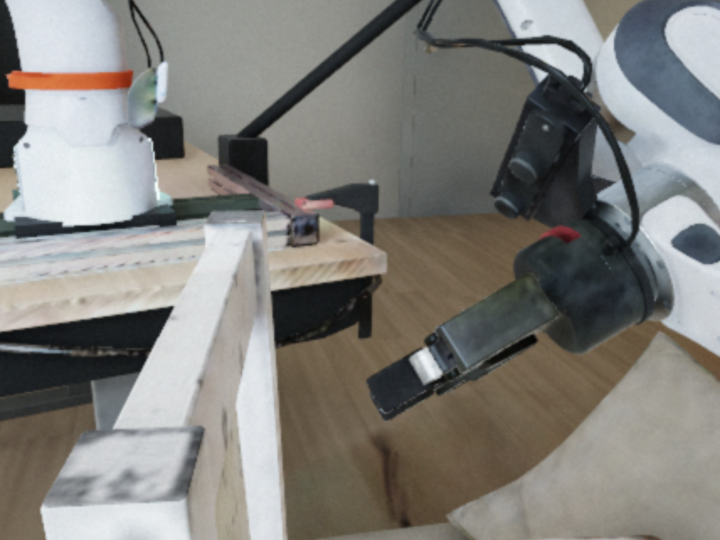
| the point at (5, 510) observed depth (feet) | 5.0 |
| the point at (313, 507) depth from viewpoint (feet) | 5.1 |
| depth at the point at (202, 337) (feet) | 0.8 |
